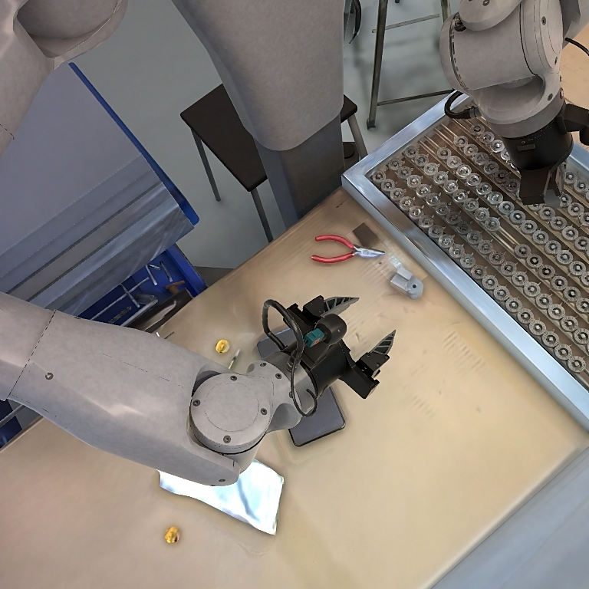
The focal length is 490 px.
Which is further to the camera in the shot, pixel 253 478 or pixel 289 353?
pixel 253 478

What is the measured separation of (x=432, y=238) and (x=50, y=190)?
52.5cm

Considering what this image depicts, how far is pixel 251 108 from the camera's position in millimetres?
639

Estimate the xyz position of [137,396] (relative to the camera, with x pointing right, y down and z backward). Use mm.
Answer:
(-132, 86, -410)

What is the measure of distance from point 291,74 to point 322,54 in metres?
0.050

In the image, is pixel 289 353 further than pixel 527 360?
No

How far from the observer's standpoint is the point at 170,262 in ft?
3.677

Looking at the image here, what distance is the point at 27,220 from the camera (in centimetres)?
57.4

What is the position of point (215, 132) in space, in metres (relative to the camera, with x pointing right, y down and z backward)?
(-0.210, -0.434, -1.303)

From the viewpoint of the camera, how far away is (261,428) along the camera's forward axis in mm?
452

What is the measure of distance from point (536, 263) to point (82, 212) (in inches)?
24.28

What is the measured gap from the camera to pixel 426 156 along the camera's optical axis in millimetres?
779

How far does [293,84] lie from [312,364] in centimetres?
35.3

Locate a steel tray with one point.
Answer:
(429, 126)

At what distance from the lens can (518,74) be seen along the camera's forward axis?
0.455 m

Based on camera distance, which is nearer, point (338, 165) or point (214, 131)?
point (338, 165)

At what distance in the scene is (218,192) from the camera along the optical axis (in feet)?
5.658

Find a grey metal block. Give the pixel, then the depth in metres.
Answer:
(412, 291), 0.710 metres

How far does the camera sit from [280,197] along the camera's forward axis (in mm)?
933
